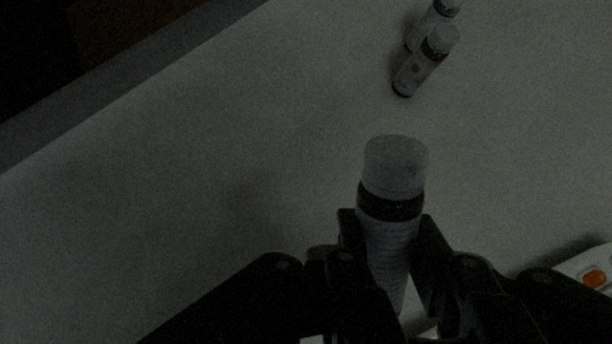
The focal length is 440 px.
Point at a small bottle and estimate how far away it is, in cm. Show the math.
Pixel: (425, 69)
Edges: (407, 60), (429, 76)
Span in the image = √((429 − 407)² + (76 − 60)²) = 27 px
True span ≈ 2.3 cm
Depth = focal length × true span ÷ span in the image = 440 × 2.3 ÷ 27 = 37.5 cm
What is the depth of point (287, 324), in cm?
11.9
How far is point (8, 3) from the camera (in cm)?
30.6
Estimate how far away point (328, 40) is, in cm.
41.0
